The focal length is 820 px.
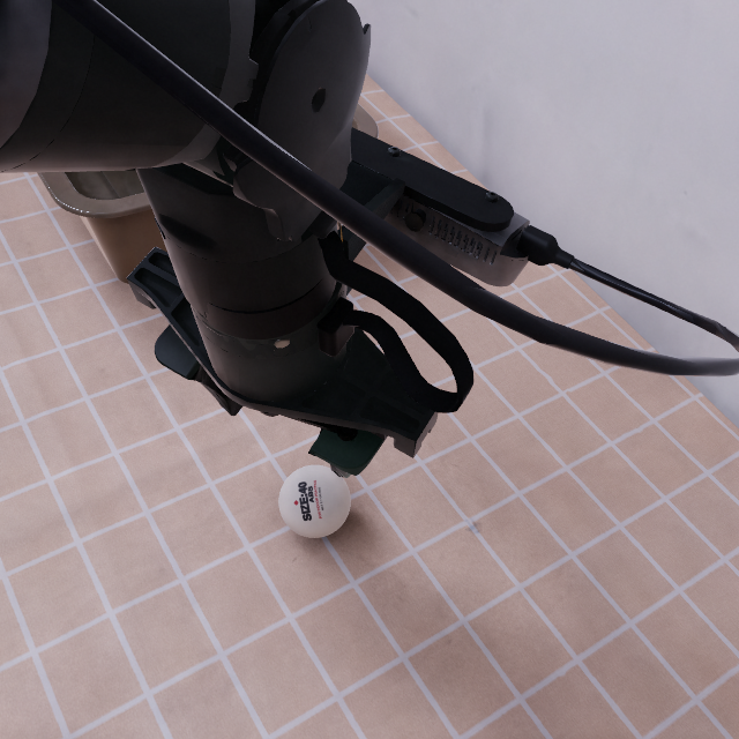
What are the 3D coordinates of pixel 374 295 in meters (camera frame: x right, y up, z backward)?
(0.002, 0.022, -0.245)

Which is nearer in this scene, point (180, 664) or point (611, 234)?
point (180, 664)

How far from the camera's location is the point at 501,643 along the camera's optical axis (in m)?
0.431

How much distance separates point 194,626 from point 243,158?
0.986ft

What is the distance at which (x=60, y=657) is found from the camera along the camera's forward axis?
40.4cm

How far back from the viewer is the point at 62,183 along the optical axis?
1.661 ft

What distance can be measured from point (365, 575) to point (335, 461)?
0.464 ft

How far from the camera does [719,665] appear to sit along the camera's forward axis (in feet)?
1.428

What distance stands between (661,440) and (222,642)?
1.006ft

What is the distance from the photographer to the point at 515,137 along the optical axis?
0.656m

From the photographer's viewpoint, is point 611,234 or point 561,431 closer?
point 561,431

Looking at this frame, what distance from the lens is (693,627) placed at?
44.8 centimetres

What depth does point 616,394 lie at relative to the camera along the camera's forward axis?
560 millimetres

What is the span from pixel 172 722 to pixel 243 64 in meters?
0.325

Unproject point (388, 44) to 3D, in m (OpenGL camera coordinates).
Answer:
(0.018, 0.308, -0.773)

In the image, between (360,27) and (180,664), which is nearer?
(360,27)

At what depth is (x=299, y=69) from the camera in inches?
7.25

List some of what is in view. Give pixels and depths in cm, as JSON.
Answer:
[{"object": "white table tennis ball", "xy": [306, 498], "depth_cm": 43.6}]
